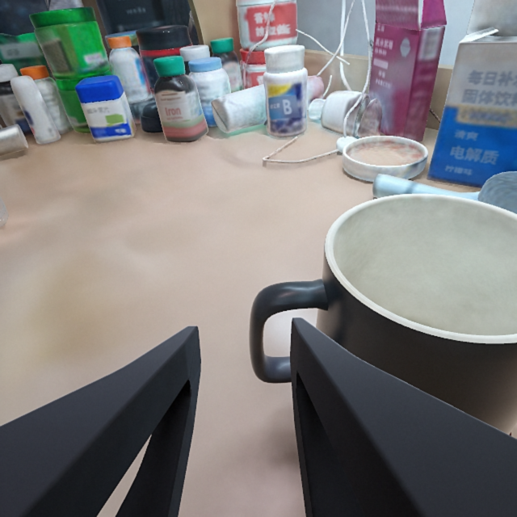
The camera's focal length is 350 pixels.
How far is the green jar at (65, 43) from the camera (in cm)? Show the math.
Actual size: about 9.4 cm
Opposite edges: (42, 50), (100, 33)
Size in pixels = sqrt((100 - 42)^2 + (50 - 33)^2) = 60 px
Depth = focal length * actual size / size in pixels = 350 * 9.4 / 60 = 54.8 cm
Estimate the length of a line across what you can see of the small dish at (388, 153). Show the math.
Actual size: about 9.1 cm
Opposite edges: (342, 158), (427, 158)
Size in pixels = 427 - 342 = 85 px
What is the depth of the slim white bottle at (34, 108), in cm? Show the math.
Actual size: about 3.9 cm
Opposite edges: (23, 114), (45, 104)
Size in pixels = sqrt((45 - 23)^2 + (114 - 104)^2) = 24 px
Depth = focal length * actual size / size in pixels = 350 * 3.9 / 24 = 56.9 cm
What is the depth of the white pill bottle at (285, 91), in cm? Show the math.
Actual size: about 5.9 cm
Opposite edges: (264, 91), (306, 91)
Size in pixels = 306 - 264 = 42 px
Depth = focal length * actual size / size in pixels = 350 * 5.9 / 42 = 49.2 cm
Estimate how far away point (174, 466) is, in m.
0.073
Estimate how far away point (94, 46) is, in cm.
56.0
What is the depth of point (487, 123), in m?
0.322
